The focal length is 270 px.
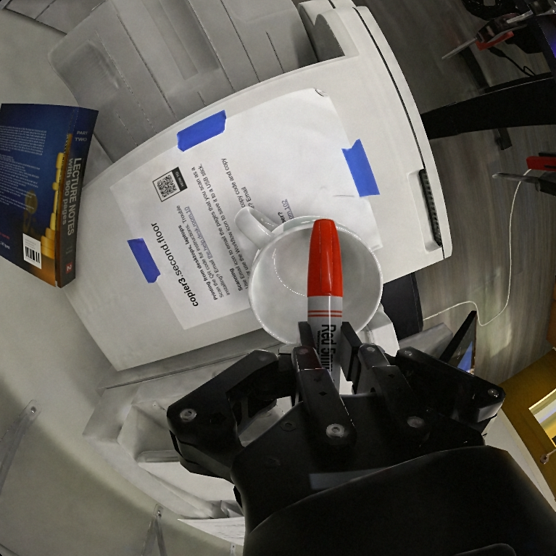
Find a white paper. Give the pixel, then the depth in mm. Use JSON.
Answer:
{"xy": [222, 529], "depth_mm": 364}

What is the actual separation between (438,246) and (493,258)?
1.530 meters

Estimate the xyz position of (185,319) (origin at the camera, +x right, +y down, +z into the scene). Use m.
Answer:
(-0.124, 0.056, 0.347)

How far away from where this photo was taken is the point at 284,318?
0.926 ft

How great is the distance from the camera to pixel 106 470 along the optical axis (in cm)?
40.4

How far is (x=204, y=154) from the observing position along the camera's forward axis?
0.268 metres

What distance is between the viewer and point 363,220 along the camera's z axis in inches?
11.51

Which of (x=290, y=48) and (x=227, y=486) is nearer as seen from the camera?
(x=290, y=48)

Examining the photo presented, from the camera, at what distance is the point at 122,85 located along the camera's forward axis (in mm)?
266

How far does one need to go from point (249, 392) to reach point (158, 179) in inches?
10.39

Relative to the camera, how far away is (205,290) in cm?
33.0

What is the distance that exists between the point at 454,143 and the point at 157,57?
1.432 metres

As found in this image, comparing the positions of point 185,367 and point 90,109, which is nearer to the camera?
point 90,109

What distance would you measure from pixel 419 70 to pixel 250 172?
137.0 centimetres

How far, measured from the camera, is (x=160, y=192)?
28.3 centimetres

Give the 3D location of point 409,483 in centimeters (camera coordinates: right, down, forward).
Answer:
(2.1, 3.3, 3.1)

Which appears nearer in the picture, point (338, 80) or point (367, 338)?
point (338, 80)

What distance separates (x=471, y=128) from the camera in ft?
1.341
